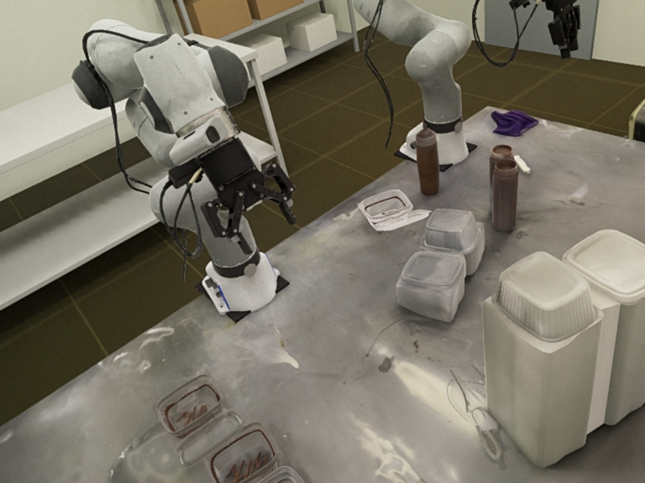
Taking depth into account, pixel column 342, row 253 and the clear plastic container seen at column 432, row 274 are 0.313m apart.
Taking depth into account, the clear plastic tray seen at column 377, row 206 and pixel column 534, row 320 are 0.825m apart.
Taking depth into account, the purple cloth seen at column 521, row 123 and pixel column 506, row 408 are 1.127m apart.
Taking depth into account, pixel column 160, row 105 and pixel column 615, row 355 are 0.766m apart.
Taking depth into account, pixel column 493, row 164 and pixel column 192, row 359 are 0.859m apart.
In the comparison between the purple cloth seen at column 521, row 123 and the clear plastic container seen at column 432, row 274, the closer to the camera is the clear plastic container.
Of pixel column 342, row 253 and pixel column 615, row 355, the camera is closer to pixel column 615, row 355.
The camera sees the clear plastic tray seen at column 377, row 206 at a depth of 1.475m.
